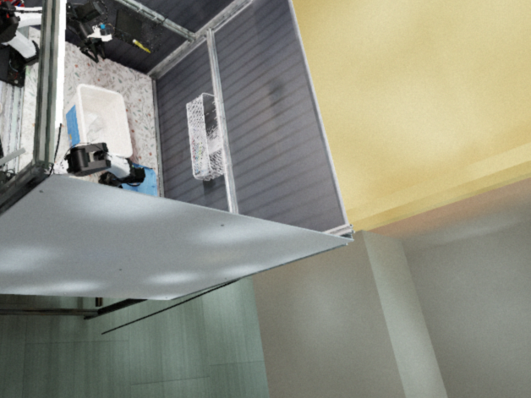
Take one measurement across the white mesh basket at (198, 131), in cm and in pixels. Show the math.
Actual size ≈ 39.3 cm
Edges: (201, 94), (210, 179)
Apparent size = √((210 - 201)² + (179 - 94)²) = 85 px
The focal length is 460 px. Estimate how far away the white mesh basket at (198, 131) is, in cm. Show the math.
Depth = focal length × actual size / apparent size = 460 × 39.3 / 85 = 212.7 cm
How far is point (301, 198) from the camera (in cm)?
169.6
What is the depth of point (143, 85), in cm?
251.9
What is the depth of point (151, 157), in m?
2.347
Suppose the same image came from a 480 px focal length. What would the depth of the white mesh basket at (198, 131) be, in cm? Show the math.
Depth = focal length × actual size / apparent size = 480 × 39.3 / 85 = 221.9 cm
